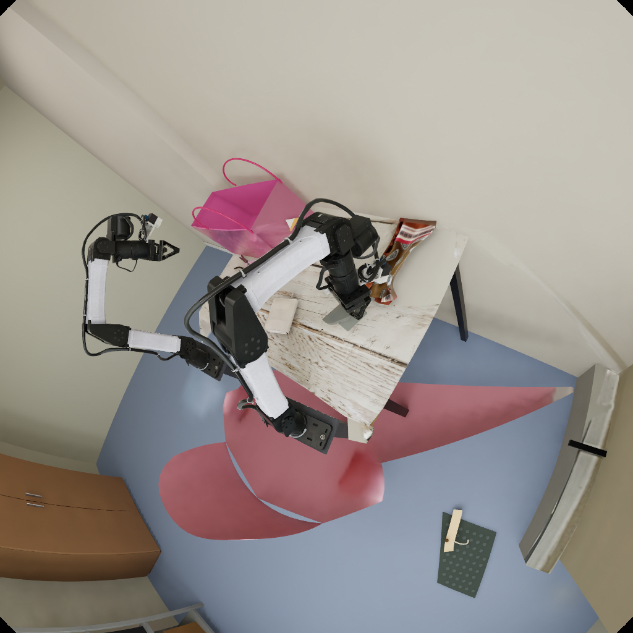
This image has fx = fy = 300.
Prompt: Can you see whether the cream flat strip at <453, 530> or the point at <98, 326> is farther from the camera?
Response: The cream flat strip at <453, 530>.

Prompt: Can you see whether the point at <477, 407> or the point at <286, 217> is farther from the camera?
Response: The point at <286, 217>.

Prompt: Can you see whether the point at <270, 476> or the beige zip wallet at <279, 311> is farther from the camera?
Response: The point at <270, 476>.

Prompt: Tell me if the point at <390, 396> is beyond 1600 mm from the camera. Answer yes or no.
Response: No.

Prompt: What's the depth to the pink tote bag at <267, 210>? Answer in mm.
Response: 948 mm.

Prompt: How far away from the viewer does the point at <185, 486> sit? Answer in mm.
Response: 920 mm.

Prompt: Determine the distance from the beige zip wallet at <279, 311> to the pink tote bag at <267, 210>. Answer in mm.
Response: 341 mm.

